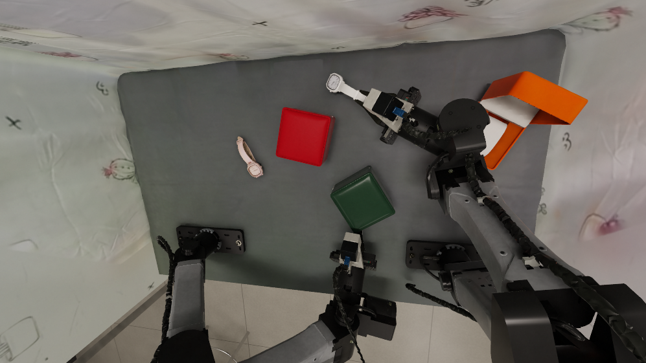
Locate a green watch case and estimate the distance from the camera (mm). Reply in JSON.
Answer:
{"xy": [364, 192], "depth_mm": 507}

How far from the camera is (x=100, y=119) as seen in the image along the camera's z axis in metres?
0.590

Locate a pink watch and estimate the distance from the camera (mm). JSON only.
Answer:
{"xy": [243, 152], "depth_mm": 589}

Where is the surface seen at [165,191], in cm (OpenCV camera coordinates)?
(-44.0, 2.5, 68.6)

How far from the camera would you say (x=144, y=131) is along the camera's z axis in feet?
2.126

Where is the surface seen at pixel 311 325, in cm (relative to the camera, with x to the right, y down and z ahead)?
(-2.1, 24.8, 43.9)

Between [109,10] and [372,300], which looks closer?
[109,10]

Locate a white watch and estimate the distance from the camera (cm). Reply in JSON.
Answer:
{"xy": [335, 84], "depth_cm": 48.2}

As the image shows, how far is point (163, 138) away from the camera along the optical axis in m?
0.644

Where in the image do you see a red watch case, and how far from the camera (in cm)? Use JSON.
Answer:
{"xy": [308, 128], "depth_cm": 49.1}

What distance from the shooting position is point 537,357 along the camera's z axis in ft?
0.637

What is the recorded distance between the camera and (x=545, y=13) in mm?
325

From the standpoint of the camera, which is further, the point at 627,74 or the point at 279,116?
the point at 279,116

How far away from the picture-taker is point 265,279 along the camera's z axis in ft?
2.315

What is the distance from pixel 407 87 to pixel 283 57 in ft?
0.898

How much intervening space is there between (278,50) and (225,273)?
610 millimetres

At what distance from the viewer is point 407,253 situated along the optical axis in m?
0.595

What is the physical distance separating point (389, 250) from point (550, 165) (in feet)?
1.212

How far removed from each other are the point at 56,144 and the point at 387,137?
657mm

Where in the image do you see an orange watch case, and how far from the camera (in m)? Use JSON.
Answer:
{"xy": [520, 103], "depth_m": 0.450}

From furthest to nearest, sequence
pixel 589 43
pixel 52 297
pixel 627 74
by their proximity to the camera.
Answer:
pixel 52 297 → pixel 589 43 → pixel 627 74

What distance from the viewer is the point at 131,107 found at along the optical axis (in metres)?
0.636
